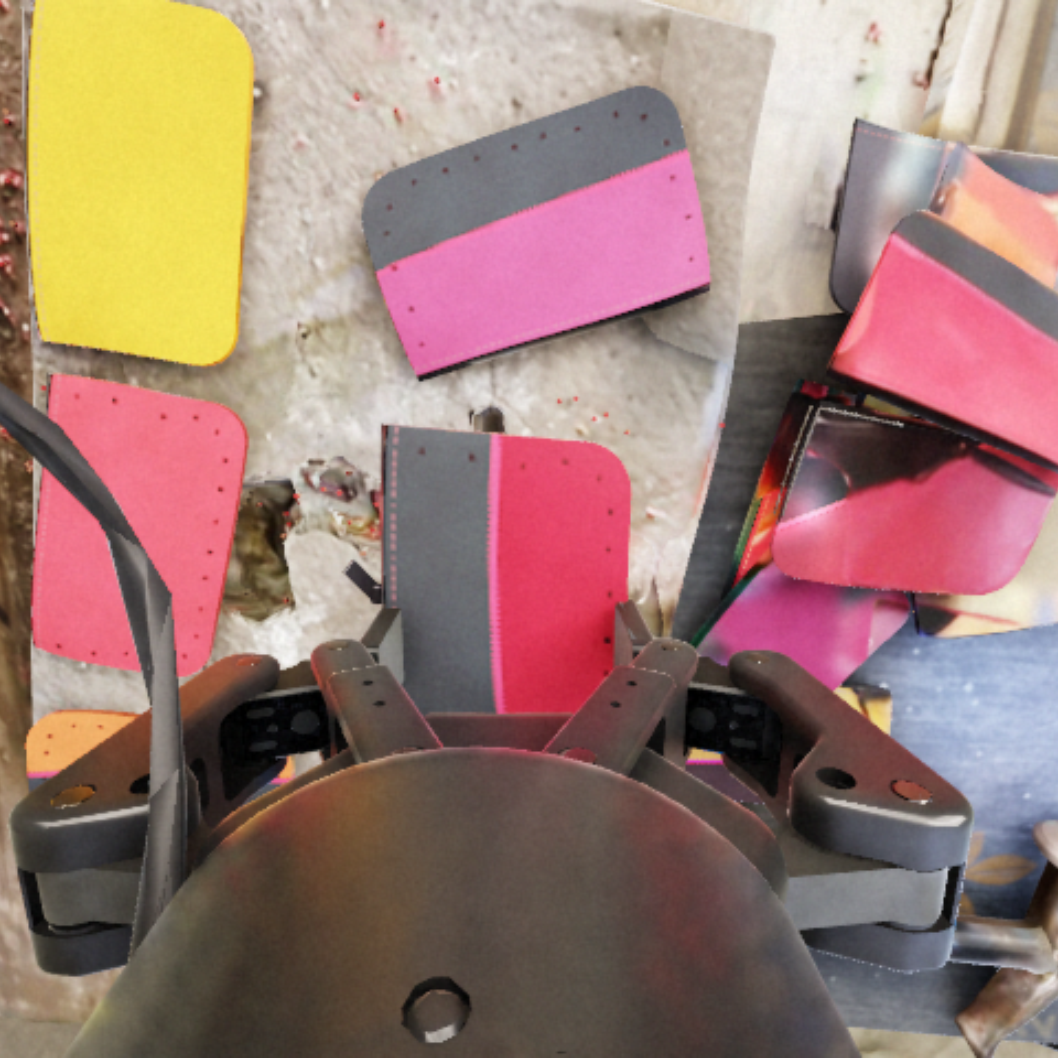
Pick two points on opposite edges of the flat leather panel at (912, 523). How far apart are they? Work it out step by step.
True size ≈ 7.2 cm
Edge pixels: (892, 590), (941, 428)
Size in the image = √((941 − 892)² + (590 − 428)²) = 169 px
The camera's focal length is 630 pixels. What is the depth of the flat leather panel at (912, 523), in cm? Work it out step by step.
Distance from the camera = focal length × true size ÷ size in the image = 630 × 7.2 ÷ 169 = 26.8 cm
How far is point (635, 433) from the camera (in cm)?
24.1
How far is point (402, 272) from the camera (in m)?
0.218
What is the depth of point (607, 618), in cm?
18.4
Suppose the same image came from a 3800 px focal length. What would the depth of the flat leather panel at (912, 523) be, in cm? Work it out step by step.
Distance from the camera = focal length × true size ÷ size in the image = 3800 × 7.2 ÷ 169 = 161.9 cm
